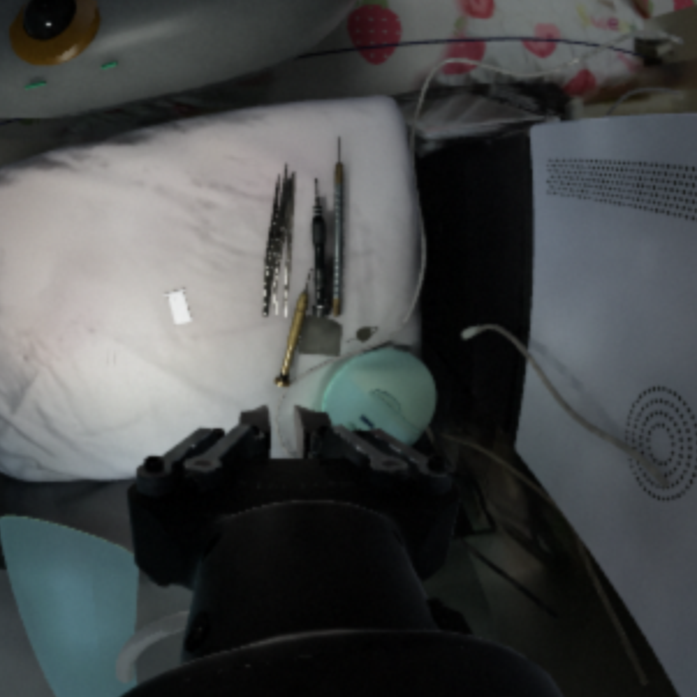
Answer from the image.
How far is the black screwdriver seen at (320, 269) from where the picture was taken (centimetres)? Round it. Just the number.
40

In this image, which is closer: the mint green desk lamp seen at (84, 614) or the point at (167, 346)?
mint green desk lamp seen at (84, 614)

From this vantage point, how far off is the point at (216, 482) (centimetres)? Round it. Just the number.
11

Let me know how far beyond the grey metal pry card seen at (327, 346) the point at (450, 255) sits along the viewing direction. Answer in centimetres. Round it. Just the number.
10

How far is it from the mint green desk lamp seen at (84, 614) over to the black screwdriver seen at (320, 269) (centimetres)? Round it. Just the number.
32

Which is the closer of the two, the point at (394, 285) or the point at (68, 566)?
point at (68, 566)

